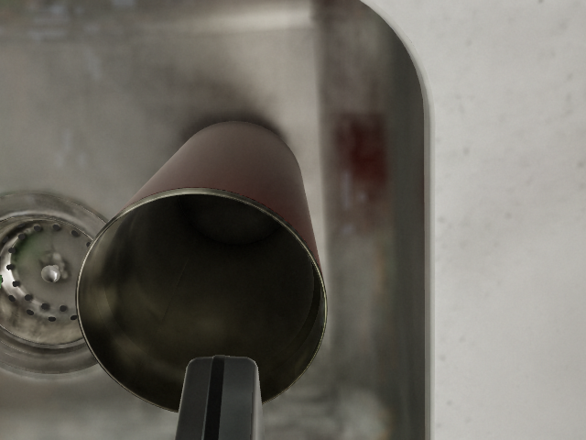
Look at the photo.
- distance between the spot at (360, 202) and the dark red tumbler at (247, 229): 6 centimeters
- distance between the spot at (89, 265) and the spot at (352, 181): 17 centimeters
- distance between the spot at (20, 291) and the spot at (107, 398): 8 centimeters
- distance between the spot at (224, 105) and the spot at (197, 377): 28 centimeters
